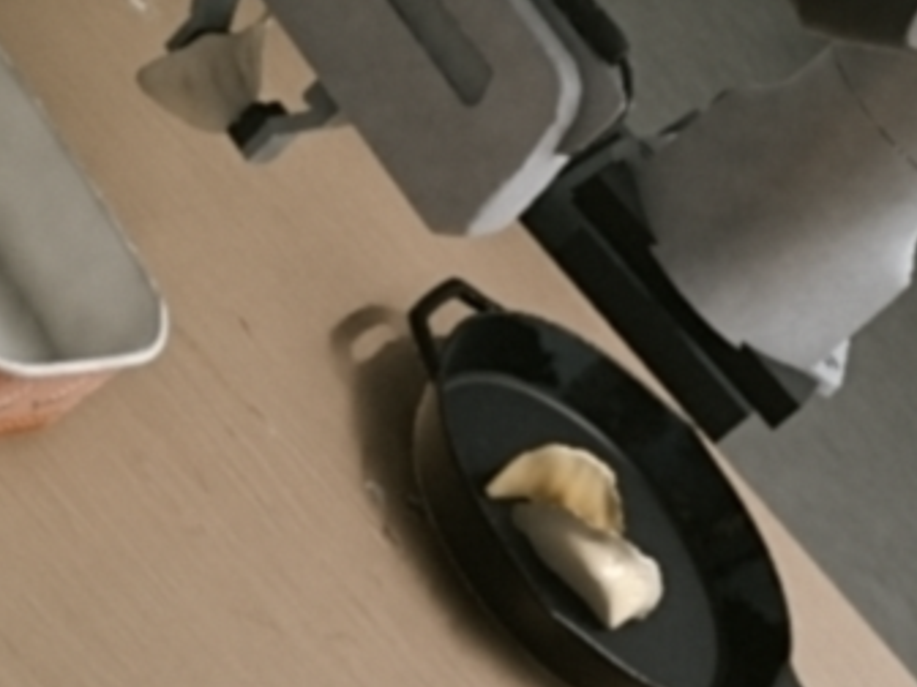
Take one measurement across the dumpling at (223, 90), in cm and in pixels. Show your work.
Physical size ≈ 3.1 cm
Opposite edges: (199, 38), (237, 119)
Size in pixels = √((237 - 199)² + (119 - 38)²) = 89 px
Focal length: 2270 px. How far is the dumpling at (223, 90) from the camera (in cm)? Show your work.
Depth = focal length · physical size / size in pixels = 2270 · 3.1 / 89 = 79.1 cm
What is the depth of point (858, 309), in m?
1.260
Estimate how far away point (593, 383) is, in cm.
107.6
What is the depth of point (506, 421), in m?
1.030
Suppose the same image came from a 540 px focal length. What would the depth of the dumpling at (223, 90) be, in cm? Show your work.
Depth = focal length · physical size / size in pixels = 540 · 3.1 / 89 = 18.8 cm
